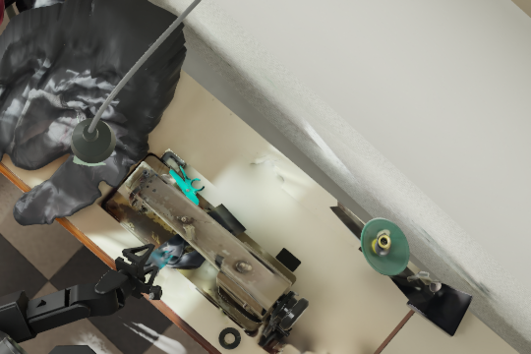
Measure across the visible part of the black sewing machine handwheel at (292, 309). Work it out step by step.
Actual span ≈ 8.9 cm
Edge pixels: (279, 326), (303, 297)
Span in the image = √((303 − 279)² + (326 − 297)²) = 38 px
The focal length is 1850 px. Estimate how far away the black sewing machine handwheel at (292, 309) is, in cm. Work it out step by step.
Depth = focal length × actual span ÷ span in the image = 1850 × 8.9 ÷ 38 = 433.3 cm
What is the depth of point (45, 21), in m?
4.614
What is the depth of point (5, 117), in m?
4.613
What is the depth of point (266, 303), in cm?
433.2
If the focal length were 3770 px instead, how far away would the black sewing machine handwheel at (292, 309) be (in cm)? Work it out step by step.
Depth = focal length × actual span ÷ span in the image = 3770 × 8.9 ÷ 38 = 883.0 cm
